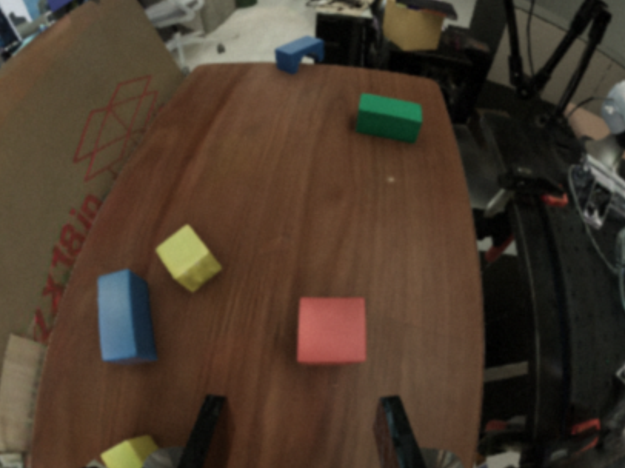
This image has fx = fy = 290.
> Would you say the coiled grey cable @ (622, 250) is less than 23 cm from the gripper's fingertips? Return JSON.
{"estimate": false}
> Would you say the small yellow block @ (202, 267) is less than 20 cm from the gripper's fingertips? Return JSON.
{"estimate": true}
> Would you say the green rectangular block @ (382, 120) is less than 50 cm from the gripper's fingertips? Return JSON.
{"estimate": true}
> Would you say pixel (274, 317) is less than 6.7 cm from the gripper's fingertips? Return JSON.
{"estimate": false}
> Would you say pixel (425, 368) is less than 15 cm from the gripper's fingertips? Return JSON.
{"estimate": true}
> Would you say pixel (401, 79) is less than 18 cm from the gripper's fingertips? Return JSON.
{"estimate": false}
